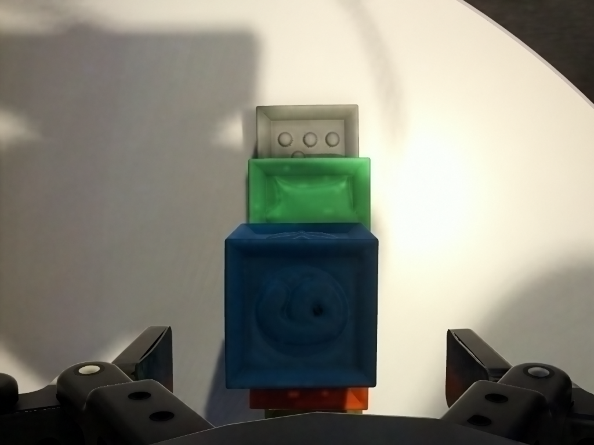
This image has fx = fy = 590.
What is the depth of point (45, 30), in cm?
35.7
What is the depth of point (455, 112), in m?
0.360
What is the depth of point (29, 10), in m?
0.356
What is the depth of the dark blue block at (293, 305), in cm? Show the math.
Actual size ≈ 5.4 cm
Edges: (224, 305), (377, 305)
Apparent size = 377 - 224 = 153 px
Depth = focal length × actual size / apparent size = 590 × 5.4 / 153 = 20.8 cm
